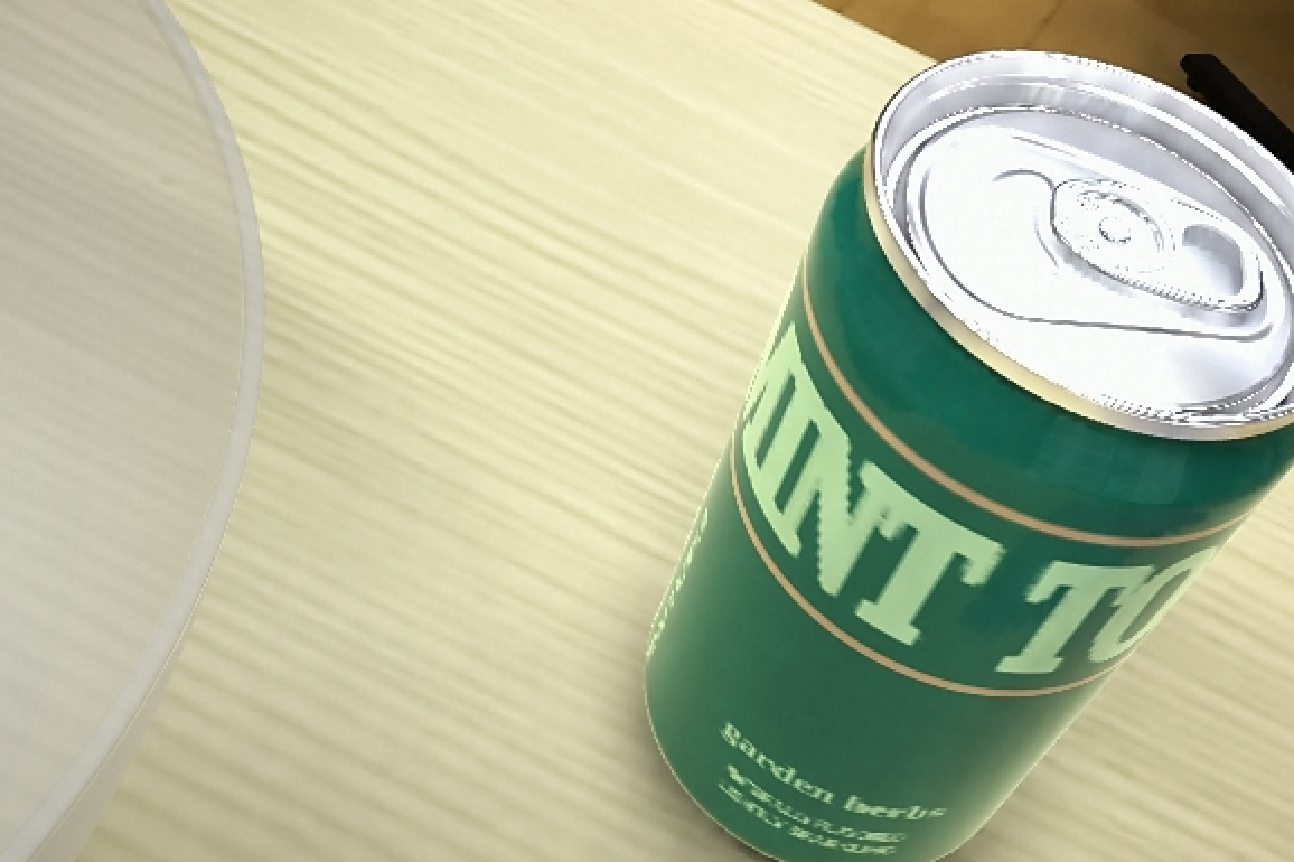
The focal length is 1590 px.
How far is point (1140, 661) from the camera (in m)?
0.269
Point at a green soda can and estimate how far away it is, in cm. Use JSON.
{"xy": [901, 482], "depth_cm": 16.1}
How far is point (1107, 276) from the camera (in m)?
0.160
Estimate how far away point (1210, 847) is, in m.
0.250
